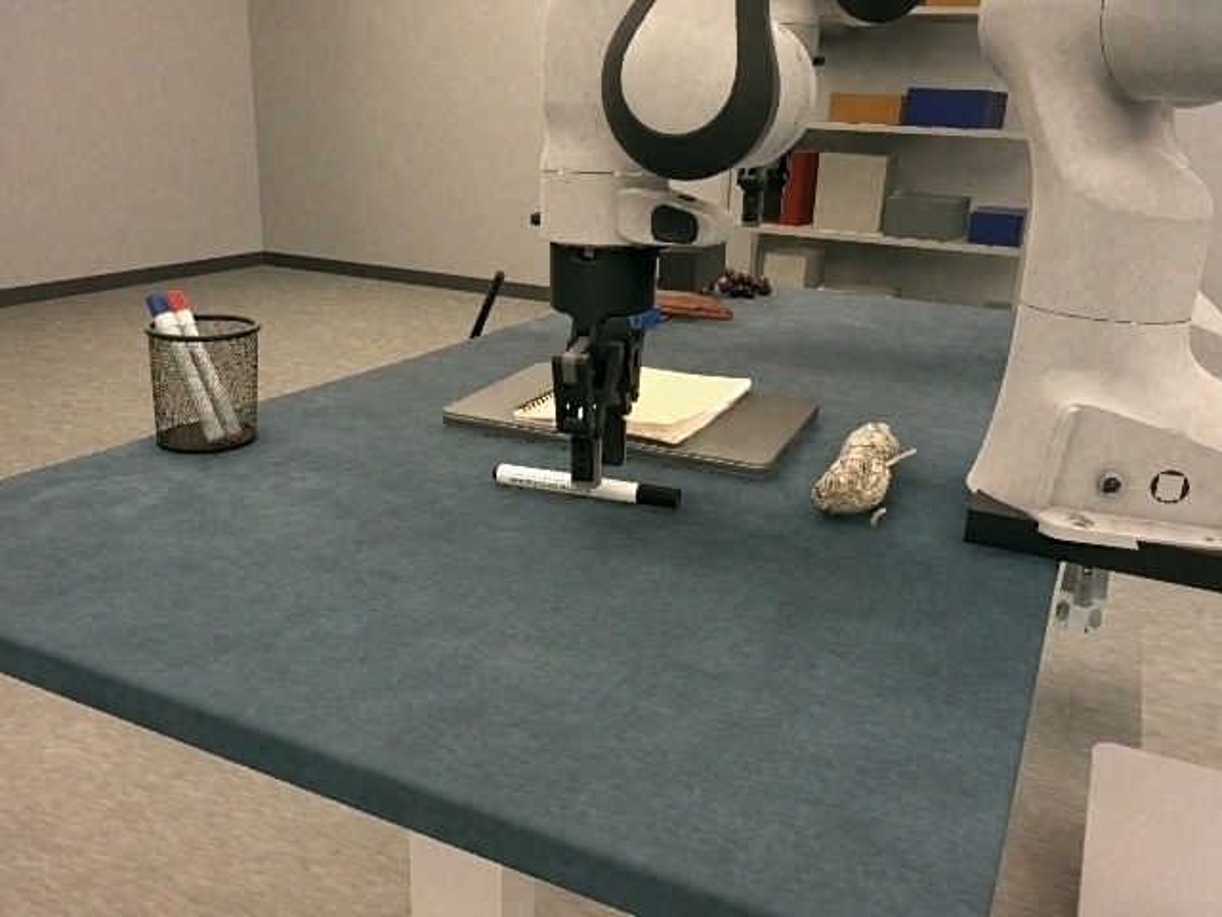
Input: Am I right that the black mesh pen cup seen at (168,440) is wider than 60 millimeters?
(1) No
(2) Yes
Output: (2)
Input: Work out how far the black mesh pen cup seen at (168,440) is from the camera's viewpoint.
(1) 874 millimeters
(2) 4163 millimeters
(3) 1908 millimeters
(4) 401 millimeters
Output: (1)
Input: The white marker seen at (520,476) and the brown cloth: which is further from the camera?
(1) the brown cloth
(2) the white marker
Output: (1)
